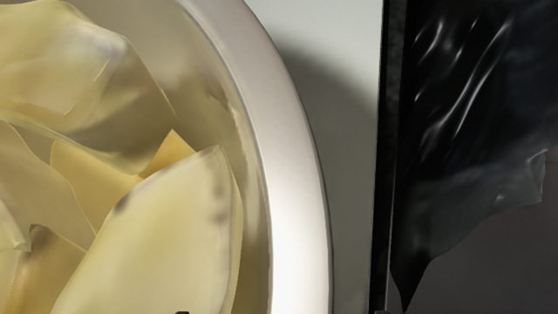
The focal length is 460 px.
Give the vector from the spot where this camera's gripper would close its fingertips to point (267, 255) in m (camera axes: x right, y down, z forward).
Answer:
(-0.005, -0.003, 0.071)

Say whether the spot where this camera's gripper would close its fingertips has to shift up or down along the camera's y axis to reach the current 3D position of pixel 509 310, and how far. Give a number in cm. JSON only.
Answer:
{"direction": "down", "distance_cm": 30.7}

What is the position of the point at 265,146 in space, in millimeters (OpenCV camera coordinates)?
(-4, -3, 126)

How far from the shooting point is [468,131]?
270mm

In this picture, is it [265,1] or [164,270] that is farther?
[265,1]

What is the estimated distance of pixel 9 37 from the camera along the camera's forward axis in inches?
5.23

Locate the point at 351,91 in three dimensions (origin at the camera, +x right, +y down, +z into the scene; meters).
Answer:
(0.040, -0.036, 0.250)

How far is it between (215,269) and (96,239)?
0.04m

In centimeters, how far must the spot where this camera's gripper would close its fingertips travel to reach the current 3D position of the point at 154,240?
4.8

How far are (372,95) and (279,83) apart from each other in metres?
0.13

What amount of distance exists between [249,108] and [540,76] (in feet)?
0.69

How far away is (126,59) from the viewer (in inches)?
5.17

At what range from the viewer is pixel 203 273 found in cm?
13.3

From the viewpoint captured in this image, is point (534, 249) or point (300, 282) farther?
point (534, 249)

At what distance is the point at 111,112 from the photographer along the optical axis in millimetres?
137

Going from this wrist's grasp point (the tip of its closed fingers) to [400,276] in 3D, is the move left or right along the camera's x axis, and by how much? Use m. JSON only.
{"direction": "right", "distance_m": 0.075}

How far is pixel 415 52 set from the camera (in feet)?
0.92

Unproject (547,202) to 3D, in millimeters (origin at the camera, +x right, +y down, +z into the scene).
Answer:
(640, 109, 1085)

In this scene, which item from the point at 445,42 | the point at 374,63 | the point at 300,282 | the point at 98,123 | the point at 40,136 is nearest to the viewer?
the point at 300,282

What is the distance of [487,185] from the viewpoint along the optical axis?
0.963 feet

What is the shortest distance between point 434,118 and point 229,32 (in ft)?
0.58

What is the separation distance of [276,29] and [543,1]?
153 mm

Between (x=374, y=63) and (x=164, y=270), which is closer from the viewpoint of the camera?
(x=164, y=270)

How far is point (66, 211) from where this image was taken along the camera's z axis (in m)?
0.15

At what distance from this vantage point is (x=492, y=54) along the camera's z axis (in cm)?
26.5

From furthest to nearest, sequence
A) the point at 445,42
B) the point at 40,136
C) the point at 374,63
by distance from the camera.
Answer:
1. the point at 445,42
2. the point at 374,63
3. the point at 40,136

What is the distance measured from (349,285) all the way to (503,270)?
39.21 inches
